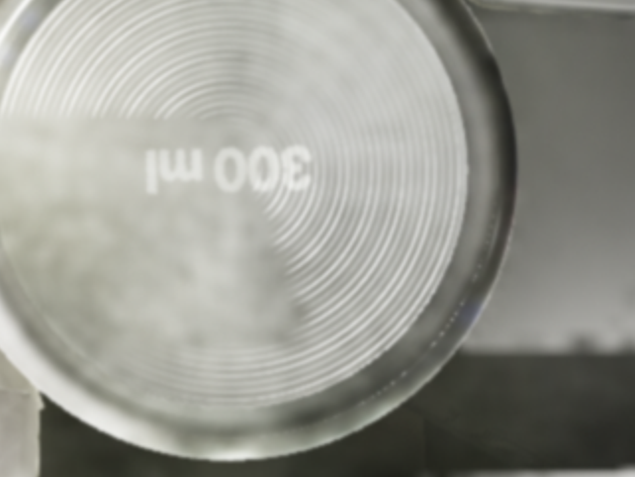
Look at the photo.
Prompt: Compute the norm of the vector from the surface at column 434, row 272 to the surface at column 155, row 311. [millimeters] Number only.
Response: 27

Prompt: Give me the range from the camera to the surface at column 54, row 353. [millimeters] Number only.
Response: 143

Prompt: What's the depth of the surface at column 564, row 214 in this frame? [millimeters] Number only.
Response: 216

